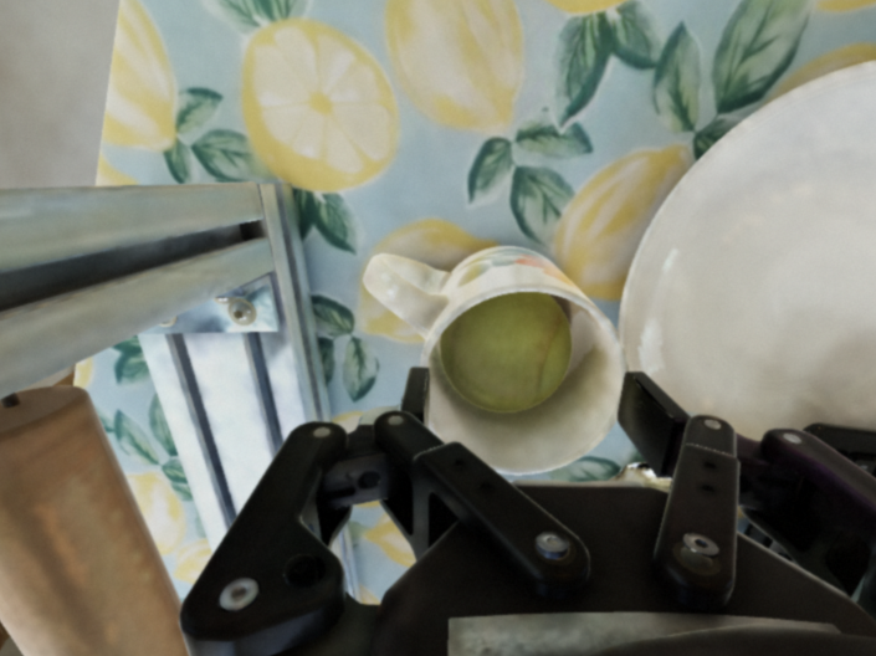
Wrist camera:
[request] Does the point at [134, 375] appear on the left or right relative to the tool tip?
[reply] Horizontally, the point at [134, 375] is offset from the gripper to the left.
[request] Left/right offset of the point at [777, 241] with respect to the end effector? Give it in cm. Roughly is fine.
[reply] Relative to the jaws, the side-to-side position of the point at [777, 241] is 15 cm to the right.
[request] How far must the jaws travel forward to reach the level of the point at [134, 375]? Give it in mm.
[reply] The gripper's remaining advance to be level with the point at [134, 375] is 108 mm.
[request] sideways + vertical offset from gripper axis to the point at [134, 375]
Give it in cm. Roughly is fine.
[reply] The alignment correction needed for the point at [134, 375] in gripper coordinates is 23 cm to the left and 4 cm down.
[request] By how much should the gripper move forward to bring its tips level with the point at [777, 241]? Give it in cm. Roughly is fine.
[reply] The approach depth from the fingertips to the point at [777, 241] is about 8 cm.
